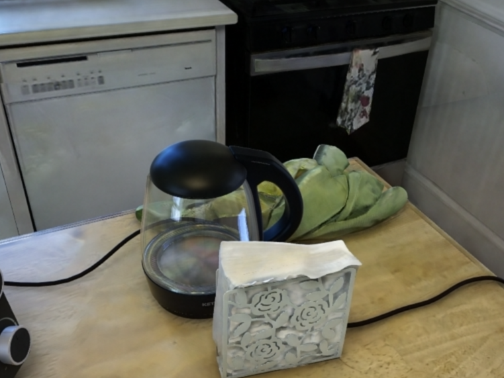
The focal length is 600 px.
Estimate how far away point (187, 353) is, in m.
0.76
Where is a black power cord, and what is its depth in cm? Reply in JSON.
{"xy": [420, 304], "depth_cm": 86.6}
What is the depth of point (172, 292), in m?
0.76
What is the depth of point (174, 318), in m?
0.80
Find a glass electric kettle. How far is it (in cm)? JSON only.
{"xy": [200, 200], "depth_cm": 70.1}
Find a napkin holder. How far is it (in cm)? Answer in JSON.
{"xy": [291, 329], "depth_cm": 71.2}
